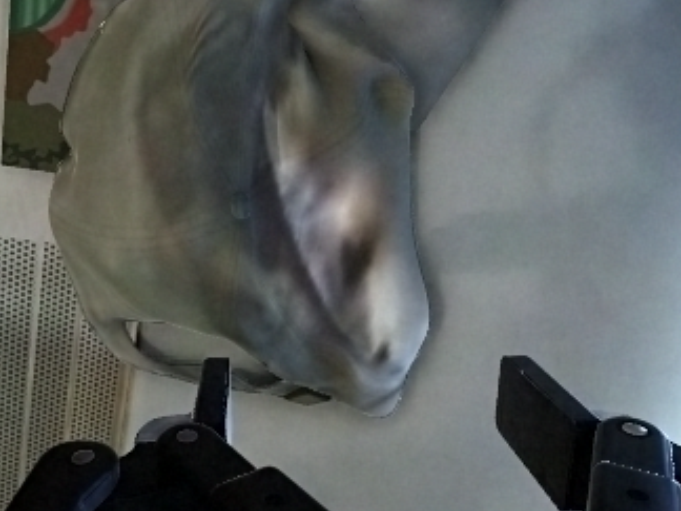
The grey cap at x=194, y=188 has a depth from the camera of 19.9 centimetres.
Of the point at x=417, y=337 and the point at x=625, y=335, the more remote from the camera is the point at x=625, y=335.
The point at x=251, y=51 lies at roughly 20.9 centimetres from the camera.
In this photo, of the point at x=263, y=509 and the point at x=419, y=129, the one closer to the camera is the point at x=263, y=509.
The camera is separated from the point at x=661, y=411 by 37.4 centimetres.
From the viewpoint of this photo, the point at x=97, y=242 is 20.7 centimetres away.
